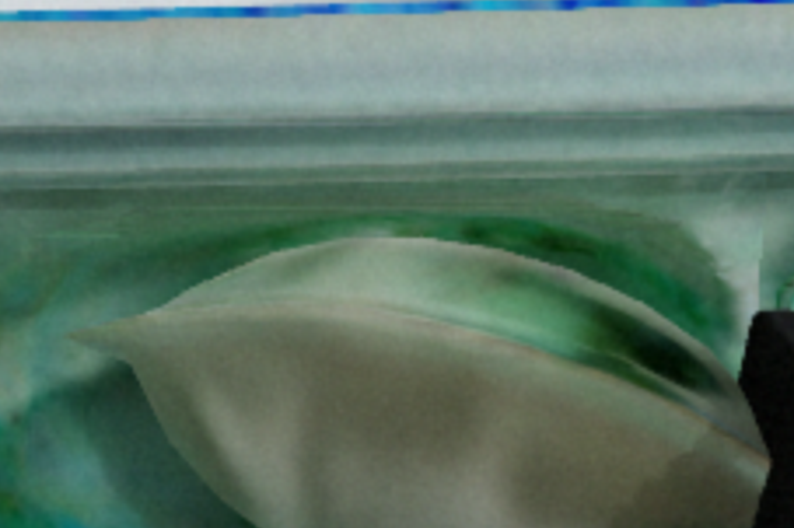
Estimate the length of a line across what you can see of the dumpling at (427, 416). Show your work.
True size: about 4.7 cm
Endpoints: (103, 321), (754, 513)
Size in pixels = sqrt((754 - 103)^2 + (513 - 321)^2) = 679 px
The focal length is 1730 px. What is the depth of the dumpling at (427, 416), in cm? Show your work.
Depth = focal length * true size / size in pixels = 1730 * 4.7 / 679 = 12.0 cm
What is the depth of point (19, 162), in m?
0.120
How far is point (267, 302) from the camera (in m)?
0.118
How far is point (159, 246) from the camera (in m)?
0.141
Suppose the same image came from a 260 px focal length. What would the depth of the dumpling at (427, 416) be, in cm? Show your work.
Depth = focal length * true size / size in pixels = 260 * 4.7 / 679 = 1.8 cm
